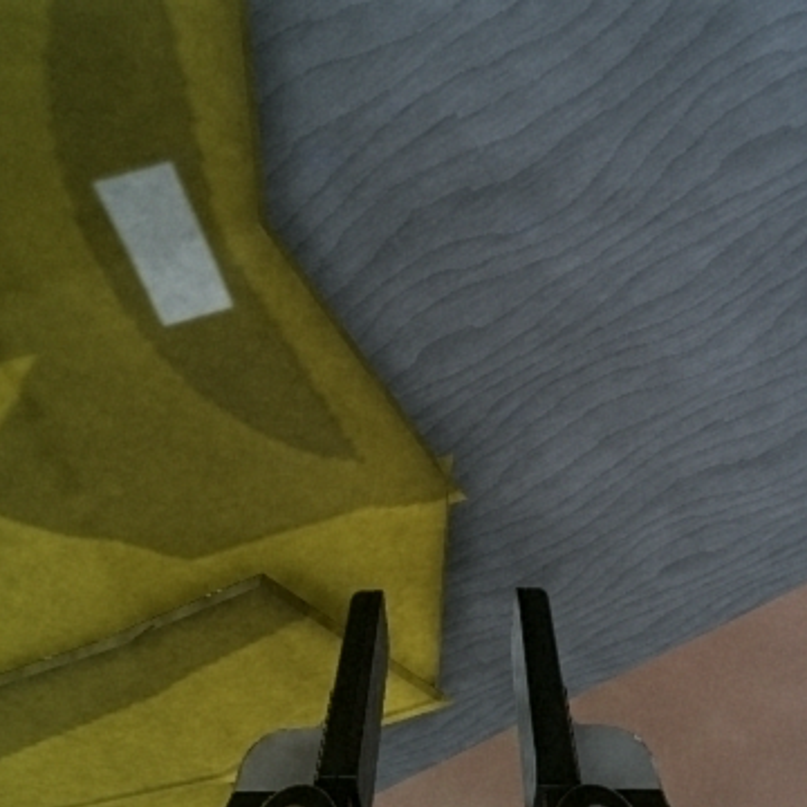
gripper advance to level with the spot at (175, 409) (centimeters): 1.2
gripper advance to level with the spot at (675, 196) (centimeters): 3.0
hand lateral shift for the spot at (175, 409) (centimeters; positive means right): -5.1
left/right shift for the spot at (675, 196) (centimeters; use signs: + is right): 4.1
